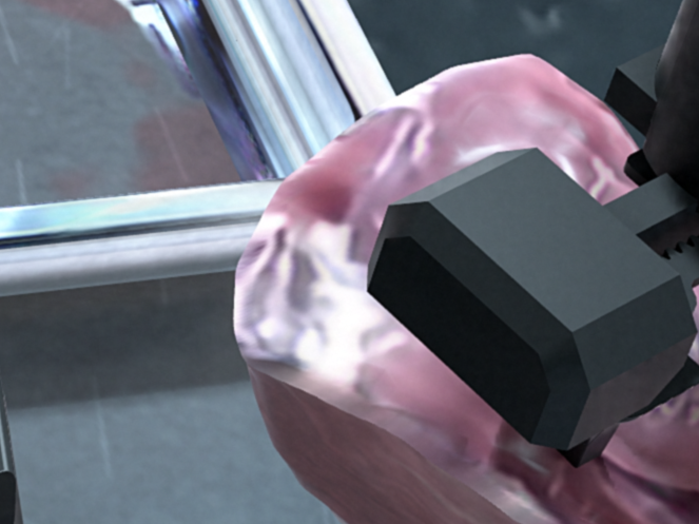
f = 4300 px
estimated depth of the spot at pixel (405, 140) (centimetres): 102.0
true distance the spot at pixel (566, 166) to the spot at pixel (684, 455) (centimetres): 7.8
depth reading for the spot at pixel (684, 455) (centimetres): 97.0
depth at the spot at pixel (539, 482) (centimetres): 95.7
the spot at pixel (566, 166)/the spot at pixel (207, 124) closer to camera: spot at pixel (566, 166)
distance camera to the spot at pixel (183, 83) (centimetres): 128.1
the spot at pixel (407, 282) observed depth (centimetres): 89.9
